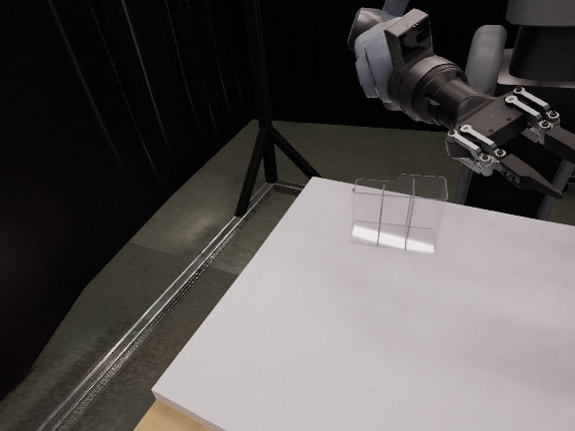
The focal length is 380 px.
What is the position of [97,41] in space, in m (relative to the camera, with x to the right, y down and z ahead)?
(-0.742, -0.678, 1.436)

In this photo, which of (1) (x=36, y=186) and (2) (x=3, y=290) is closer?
(2) (x=3, y=290)

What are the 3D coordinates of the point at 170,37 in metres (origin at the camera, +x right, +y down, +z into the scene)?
(-0.581, -0.879, 1.839)

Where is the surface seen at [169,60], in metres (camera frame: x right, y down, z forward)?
(-0.598, -0.782, 1.876)

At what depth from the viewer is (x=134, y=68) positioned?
1.652 metres

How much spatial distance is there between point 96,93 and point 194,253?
78.5cm

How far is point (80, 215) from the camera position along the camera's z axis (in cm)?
147.2

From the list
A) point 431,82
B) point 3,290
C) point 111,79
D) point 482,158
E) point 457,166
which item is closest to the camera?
point 482,158

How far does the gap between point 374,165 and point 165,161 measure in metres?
1.137

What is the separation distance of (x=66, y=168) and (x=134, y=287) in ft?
1.751

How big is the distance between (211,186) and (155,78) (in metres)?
0.615

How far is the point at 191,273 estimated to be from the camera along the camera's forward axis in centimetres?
147.7

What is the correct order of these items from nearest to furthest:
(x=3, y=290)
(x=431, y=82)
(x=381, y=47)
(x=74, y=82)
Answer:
(x=431, y=82), (x=381, y=47), (x=3, y=290), (x=74, y=82)

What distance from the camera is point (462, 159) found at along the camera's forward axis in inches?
16.54

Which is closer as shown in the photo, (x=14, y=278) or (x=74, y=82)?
(x=14, y=278)

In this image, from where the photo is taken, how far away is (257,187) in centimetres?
204.1

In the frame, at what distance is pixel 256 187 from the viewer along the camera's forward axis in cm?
204.2

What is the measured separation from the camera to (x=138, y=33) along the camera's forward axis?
5.580ft

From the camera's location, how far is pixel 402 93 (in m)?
0.481

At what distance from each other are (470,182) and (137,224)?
1.448 metres

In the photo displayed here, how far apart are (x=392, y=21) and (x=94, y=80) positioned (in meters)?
1.302

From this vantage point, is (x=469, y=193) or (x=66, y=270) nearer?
(x=469, y=193)

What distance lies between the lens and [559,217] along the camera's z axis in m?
1.667
